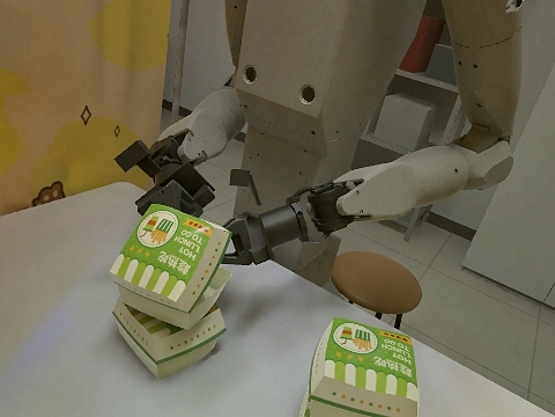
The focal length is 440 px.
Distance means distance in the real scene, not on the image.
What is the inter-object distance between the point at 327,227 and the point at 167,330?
27.1 centimetres

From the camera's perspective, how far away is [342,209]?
0.644 m

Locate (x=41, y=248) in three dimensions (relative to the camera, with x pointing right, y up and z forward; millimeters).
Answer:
(-416, -70, 786)

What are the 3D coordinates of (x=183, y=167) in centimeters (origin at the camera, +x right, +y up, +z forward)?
(-14.0, 6.1, 65.5)

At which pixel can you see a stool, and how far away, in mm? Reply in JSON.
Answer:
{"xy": [375, 276], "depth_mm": 1418}

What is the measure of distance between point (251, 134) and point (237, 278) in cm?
28.5

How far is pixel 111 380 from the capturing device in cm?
57.5

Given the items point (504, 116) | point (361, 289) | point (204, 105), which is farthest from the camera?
point (361, 289)

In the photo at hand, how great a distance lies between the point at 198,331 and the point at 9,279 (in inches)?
13.15

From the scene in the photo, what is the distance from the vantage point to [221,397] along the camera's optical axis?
58.2 cm

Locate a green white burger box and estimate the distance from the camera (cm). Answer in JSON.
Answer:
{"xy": [162, 266], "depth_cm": 53.5}

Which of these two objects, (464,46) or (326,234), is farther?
(464,46)

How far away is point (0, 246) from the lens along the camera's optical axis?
77.1 centimetres

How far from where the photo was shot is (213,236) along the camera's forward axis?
55.1 centimetres

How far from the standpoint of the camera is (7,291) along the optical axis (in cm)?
68.0

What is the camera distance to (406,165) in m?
0.736

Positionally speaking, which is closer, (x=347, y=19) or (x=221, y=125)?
(x=347, y=19)

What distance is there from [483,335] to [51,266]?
191.0 cm

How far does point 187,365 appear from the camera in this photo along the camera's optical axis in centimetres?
61.2
